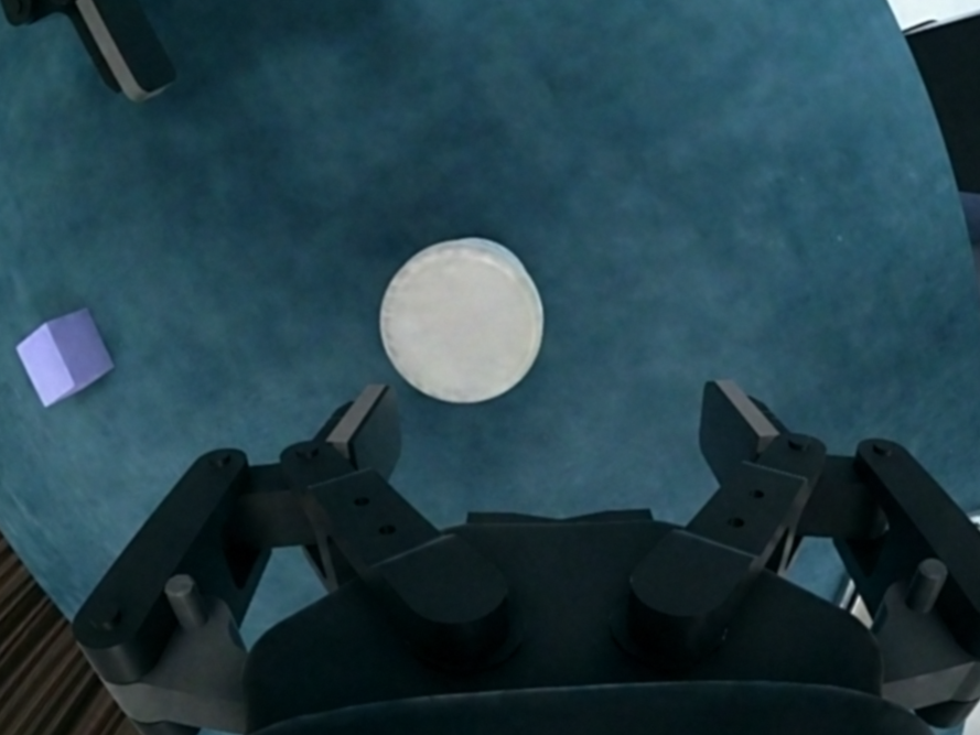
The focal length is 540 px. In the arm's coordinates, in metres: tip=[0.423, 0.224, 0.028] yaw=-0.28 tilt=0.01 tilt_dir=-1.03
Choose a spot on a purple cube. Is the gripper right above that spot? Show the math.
Purple cube: pixel (75, 350)
Going straight down, the gripper lands at: (544, 329)
Error right in the picture ≈ -0.238 m
Error up in the picture ≈ -0.005 m
Picture right, in the arm's axes = (cos(yaw), sin(yaw)) = (cos(-0.28), sin(-0.28)) = (0.961, -0.276)
Picture up, in the arm's axes = (-sin(yaw), cos(yaw)) = (0.276, 0.961)
Move = error right × picture right + error up × picture up = -0.238 × (0.961, -0.276) + (-0.005) × (0.276, 0.961) = (-0.230, 0.061) m
New position = tip + move = (0.423, 0.224) + (-0.230, 0.061) = (0.193, 0.285) m
Distance to move = √((-0.230)² + 0.061²) = 0.238 m
Lined up (within 0.02 m)? 0.238 ≥ 0.02, so no
